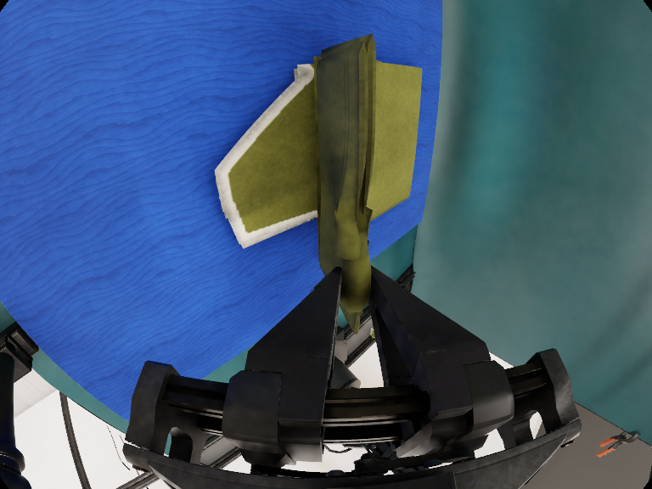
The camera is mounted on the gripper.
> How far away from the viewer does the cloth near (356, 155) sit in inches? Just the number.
4.7
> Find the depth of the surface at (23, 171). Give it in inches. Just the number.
2.9
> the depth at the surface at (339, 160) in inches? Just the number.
5.5
